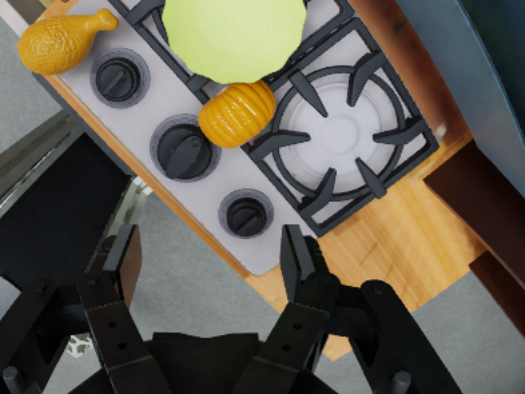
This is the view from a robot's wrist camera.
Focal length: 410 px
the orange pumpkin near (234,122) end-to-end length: 6.3 centimeters
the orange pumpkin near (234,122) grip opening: 4.4 centimeters
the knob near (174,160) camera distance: 33.4 centimeters
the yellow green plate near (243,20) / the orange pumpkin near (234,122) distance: 7.8 centimeters
